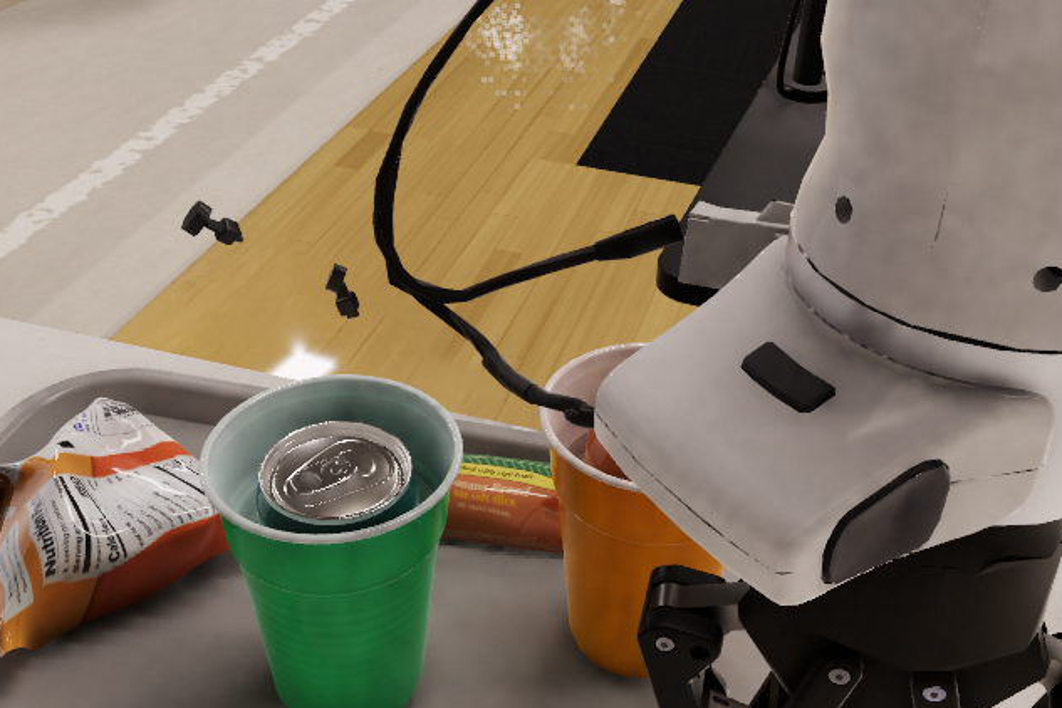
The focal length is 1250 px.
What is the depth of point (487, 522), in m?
0.57
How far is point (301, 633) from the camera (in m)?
0.45
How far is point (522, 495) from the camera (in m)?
0.57
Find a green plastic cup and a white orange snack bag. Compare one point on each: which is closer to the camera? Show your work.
Green plastic cup: at (364, 603), depth ≈ 44.1 cm
White orange snack bag: at (49, 527), depth ≈ 50.0 cm
Depths: 44.1 < 50.0
Answer: green plastic cup
